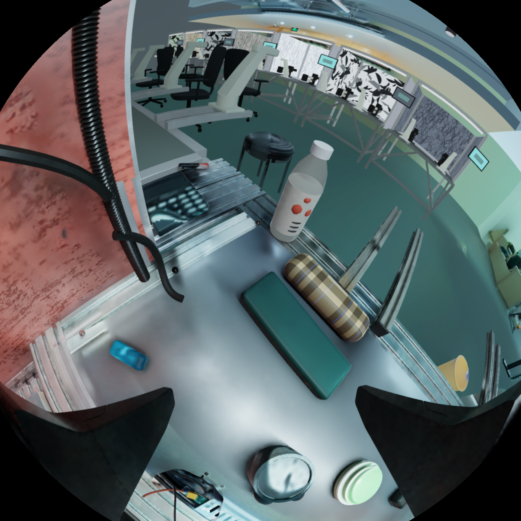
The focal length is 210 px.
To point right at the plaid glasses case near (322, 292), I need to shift nine centimetres right and three centimetres up.
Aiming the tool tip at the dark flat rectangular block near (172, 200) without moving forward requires eighteen centimetres left and twenty centimetres up.
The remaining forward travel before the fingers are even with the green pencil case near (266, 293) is twenty-two centimetres.
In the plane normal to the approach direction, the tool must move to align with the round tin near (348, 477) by twelve centimetres right and twenty-four centimetres down.
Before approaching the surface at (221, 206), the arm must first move eight centimetres left and twenty centimetres up.
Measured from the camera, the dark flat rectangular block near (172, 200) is thirty-seven centimetres away.
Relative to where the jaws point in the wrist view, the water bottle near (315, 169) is twenty-one centimetres up.
